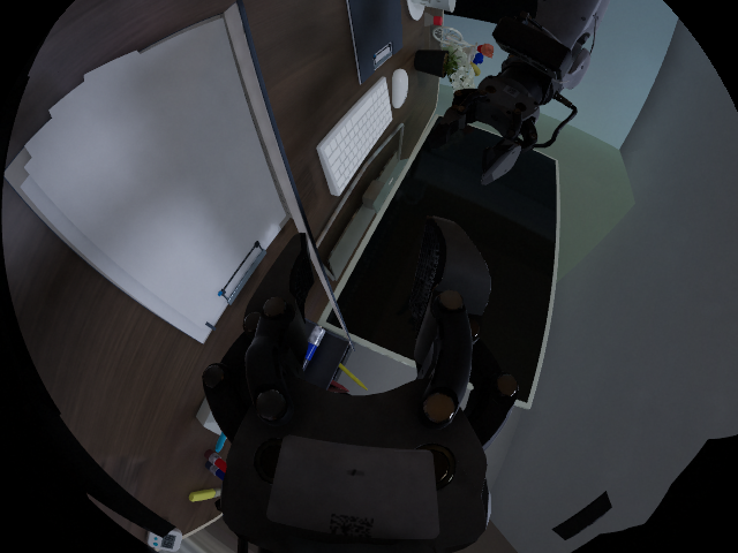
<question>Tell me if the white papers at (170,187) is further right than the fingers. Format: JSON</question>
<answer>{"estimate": false}</answer>
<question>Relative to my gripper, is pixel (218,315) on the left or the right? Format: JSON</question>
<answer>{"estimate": "left"}</answer>
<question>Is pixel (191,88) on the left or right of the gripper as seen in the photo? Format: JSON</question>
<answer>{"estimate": "left"}</answer>
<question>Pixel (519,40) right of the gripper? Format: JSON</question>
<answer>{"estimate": true}</answer>
